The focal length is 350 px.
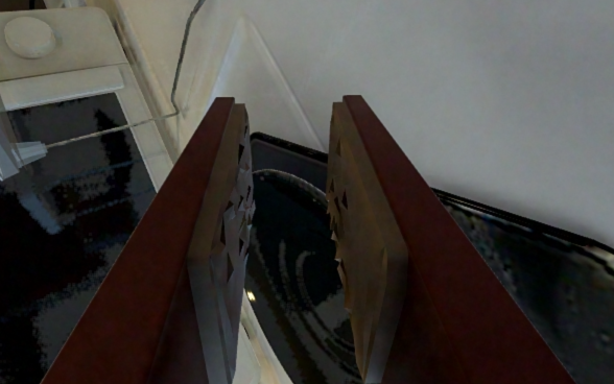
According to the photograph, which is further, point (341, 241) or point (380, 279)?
point (341, 241)

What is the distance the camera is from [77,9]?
36.7 centimetres

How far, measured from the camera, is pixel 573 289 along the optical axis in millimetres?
103

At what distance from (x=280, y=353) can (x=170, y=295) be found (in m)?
0.230

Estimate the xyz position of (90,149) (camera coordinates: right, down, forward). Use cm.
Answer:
(-21.3, -4.4, 33.5)

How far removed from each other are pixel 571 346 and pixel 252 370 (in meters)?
0.300

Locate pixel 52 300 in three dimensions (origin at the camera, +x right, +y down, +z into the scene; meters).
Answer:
(-0.211, 0.087, 0.293)

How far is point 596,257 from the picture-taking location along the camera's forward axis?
9.5 cm

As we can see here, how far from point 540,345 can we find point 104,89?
41.9 centimetres

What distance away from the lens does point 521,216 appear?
11.0 cm

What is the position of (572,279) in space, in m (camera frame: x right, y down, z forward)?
(0.072, 0.023, 0.102)

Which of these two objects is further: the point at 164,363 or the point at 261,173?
the point at 261,173

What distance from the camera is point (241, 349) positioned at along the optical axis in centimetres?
35.2

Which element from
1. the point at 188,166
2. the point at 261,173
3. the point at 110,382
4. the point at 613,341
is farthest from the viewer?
the point at 261,173

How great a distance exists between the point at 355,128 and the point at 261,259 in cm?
18.5

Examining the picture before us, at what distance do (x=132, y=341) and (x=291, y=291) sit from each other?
20.4 cm

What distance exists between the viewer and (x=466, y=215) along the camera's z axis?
0.396 feet

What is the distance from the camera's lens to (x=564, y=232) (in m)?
0.102

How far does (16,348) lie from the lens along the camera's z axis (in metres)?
0.276

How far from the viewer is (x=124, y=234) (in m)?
0.330

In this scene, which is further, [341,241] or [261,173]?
[261,173]

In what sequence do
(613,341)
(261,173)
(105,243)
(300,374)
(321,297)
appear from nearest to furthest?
1. (613,341)
2. (261,173)
3. (321,297)
4. (300,374)
5. (105,243)
